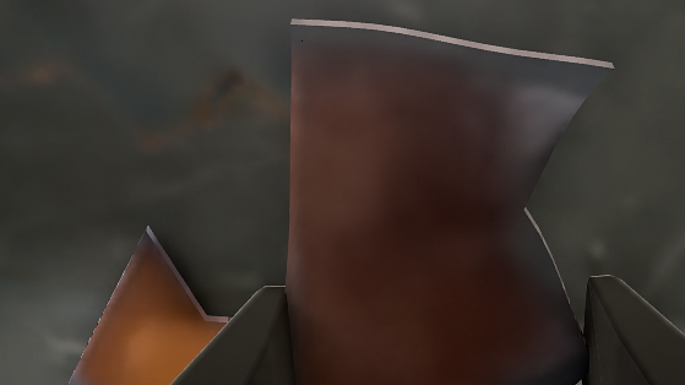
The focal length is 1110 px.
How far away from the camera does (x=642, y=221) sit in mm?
147

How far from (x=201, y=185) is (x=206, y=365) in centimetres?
5.9

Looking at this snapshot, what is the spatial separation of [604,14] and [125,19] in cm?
5.9

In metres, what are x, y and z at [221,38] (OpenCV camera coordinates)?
(-0.015, -0.019, 0.138)

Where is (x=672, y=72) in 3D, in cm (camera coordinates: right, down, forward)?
(4.1, -1.5, 13.6)

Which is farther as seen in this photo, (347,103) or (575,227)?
(575,227)

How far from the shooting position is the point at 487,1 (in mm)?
134

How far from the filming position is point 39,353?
0.17 metres

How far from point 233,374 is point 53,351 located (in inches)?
3.24

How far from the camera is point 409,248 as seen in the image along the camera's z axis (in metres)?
0.11

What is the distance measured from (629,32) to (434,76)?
4.6 cm

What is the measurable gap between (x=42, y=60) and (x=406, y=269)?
0.198ft

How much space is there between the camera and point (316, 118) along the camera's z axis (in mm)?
100

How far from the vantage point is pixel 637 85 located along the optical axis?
13.8cm

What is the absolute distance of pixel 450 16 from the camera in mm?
135

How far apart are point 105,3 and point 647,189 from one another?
7.3 cm

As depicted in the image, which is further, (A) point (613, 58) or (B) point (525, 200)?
(A) point (613, 58)

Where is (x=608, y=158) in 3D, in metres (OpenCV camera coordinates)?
(0.035, -0.004, 0.143)

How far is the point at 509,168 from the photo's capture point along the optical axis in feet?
0.33

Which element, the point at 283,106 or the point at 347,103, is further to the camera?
the point at 283,106

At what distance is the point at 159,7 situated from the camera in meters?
0.14
